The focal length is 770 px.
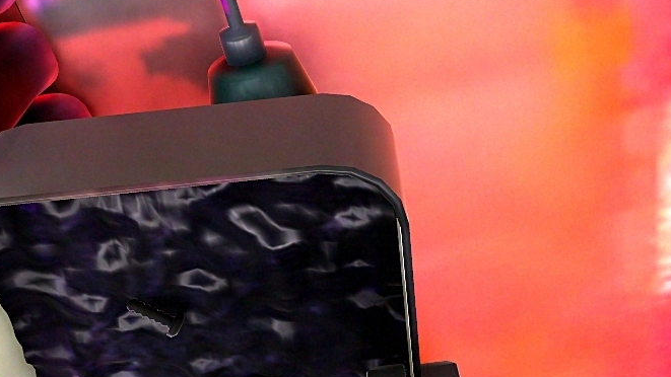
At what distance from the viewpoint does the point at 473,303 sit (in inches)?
12.27

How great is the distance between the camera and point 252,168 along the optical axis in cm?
13.4

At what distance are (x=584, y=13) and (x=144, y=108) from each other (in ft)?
0.485

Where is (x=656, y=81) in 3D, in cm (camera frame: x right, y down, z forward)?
(10.9, -3.6, 25.8)

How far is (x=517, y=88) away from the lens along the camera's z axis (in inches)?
10.22

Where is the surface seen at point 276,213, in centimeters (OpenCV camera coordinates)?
(-1.2, 0.5, 15.4)

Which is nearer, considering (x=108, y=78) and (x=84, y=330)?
(x=84, y=330)

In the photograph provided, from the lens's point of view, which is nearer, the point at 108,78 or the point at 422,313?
the point at 108,78

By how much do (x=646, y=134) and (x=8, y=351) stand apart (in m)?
0.213

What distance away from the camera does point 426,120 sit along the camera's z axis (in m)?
0.266

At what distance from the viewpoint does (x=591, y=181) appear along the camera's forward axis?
0.920 ft

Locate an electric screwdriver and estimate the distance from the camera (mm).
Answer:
(242, 66), 220 mm

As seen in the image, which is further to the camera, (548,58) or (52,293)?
(548,58)

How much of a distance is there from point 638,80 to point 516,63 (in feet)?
0.141

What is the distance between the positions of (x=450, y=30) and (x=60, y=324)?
0.485 ft

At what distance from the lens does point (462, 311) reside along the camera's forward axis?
314 millimetres

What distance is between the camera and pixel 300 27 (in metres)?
0.248

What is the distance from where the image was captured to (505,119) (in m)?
0.266
